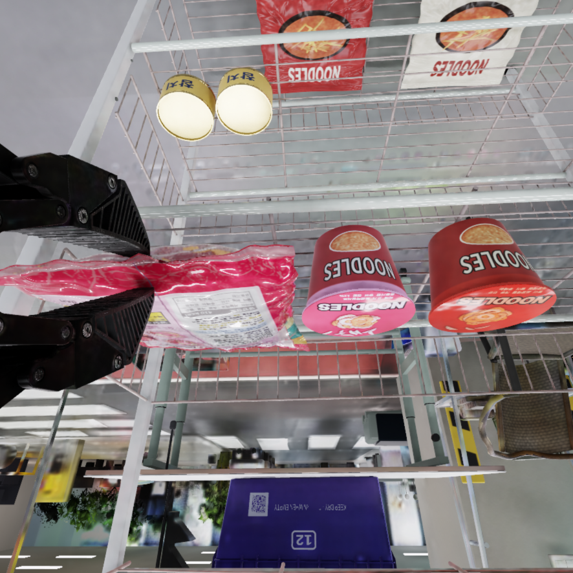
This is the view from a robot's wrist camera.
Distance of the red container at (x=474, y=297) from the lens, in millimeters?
about 268 millimeters
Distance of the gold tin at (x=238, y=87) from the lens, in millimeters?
about 430 millimeters
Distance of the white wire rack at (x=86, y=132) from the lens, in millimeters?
about 335 millimeters
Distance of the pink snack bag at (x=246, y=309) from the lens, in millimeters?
about 215 millimeters
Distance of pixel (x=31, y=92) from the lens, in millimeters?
about 800 millimeters
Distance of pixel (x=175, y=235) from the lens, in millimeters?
about 582 millimeters
